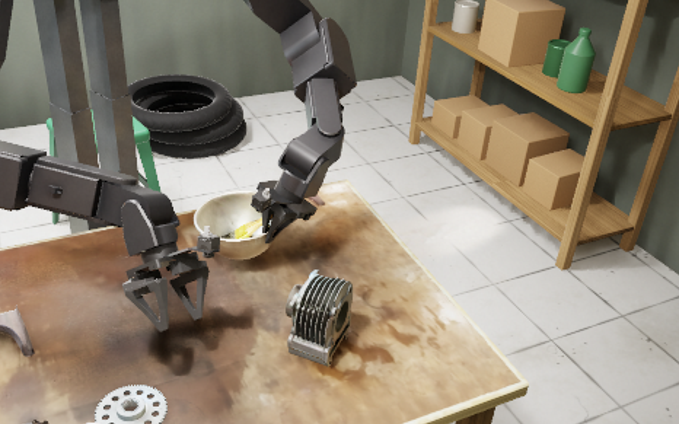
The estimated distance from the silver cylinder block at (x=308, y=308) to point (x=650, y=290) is 6.0 ft.
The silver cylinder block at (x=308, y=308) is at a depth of 3.8 ft.
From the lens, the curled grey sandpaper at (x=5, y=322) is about 4.0 ft away.
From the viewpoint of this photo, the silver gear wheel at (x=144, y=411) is 3.5 ft away.
